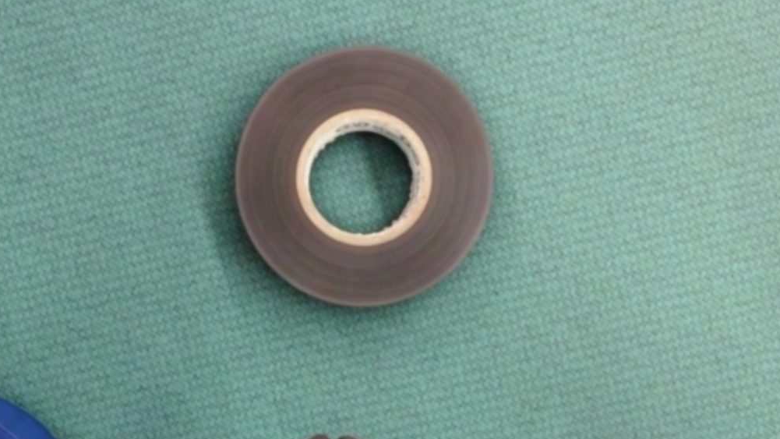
Find the true width of the black tape @ (311,107). Use centimetres. Answer: 7.1 cm
